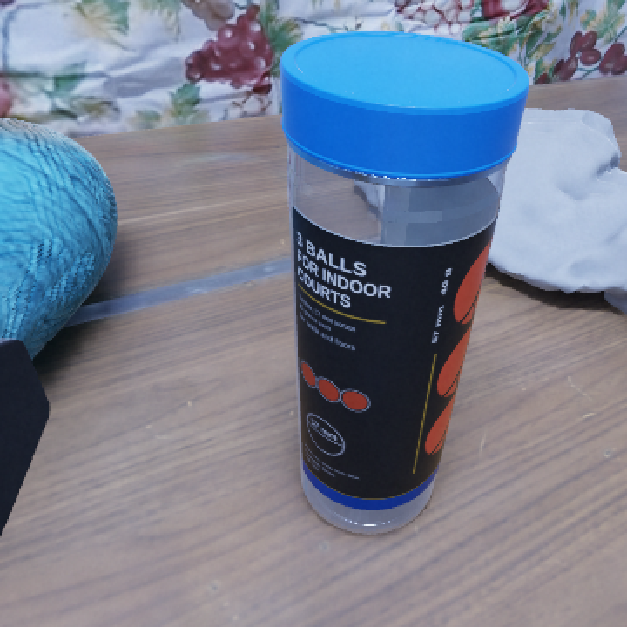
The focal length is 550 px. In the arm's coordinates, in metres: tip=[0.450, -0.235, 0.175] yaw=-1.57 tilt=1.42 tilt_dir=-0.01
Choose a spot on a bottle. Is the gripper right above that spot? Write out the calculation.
Bottle: at (408, 265)
Spot straight below the gripper: below the image
Offset right in the image ≈ 0.011 m
Offset up in the image ≈ 0.059 m
Image right, in the arm's axes = (cos(yaw), sin(yaw)) = (cos(-1.57), sin(-1.57)) = (0.001, -1.000)
Image up, in the arm's axes = (-sin(yaw), cos(yaw)) = (1.000, 0.001)
Move = offset right × image right + offset up × image up = 0.011 × (0.001, -1.000) + 0.059 × (1.000, 0.001) = (0.059, -0.011) m
Target = tip + move = (0.450, -0.235) + (0.059, -0.011) = (0.509, -0.246) m
Length of the move = √(0.059² + (-0.011)²) = 0.060 m
Lined up (within 0.02 m)? 0.060 ≥ 0.02, so no
